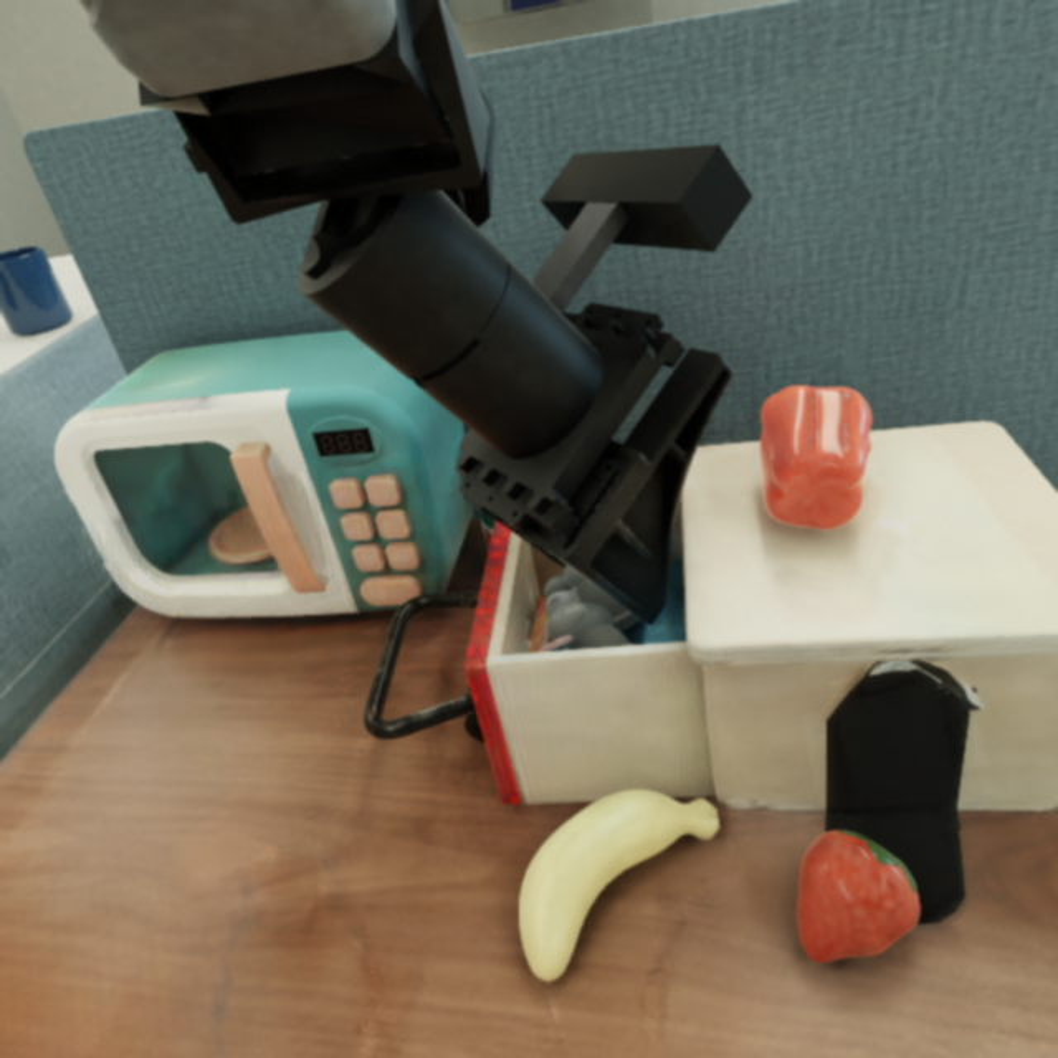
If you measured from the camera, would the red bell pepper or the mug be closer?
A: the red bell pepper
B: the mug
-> A: the red bell pepper
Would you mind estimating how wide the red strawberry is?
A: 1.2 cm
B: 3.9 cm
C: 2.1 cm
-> B: 3.9 cm
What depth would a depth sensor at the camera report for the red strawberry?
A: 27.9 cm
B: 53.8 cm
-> A: 27.9 cm
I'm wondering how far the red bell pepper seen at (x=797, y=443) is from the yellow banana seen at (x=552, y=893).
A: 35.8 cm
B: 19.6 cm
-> B: 19.6 cm
